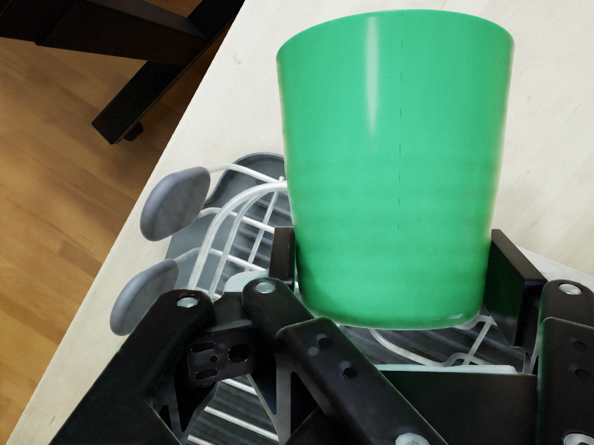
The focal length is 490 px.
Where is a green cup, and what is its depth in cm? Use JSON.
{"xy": [357, 159], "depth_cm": 12.8}
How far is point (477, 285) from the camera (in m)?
0.14
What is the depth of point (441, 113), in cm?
12.5
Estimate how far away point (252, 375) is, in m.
0.12
